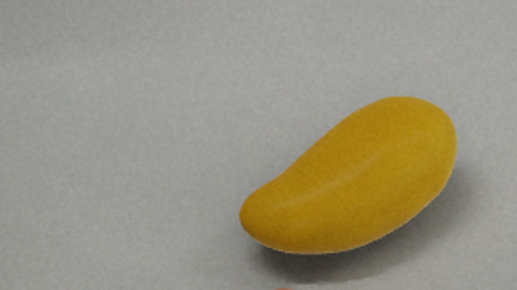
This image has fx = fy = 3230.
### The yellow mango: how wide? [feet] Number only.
0.2

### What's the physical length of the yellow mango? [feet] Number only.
0.4

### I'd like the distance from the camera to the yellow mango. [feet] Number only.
5.7

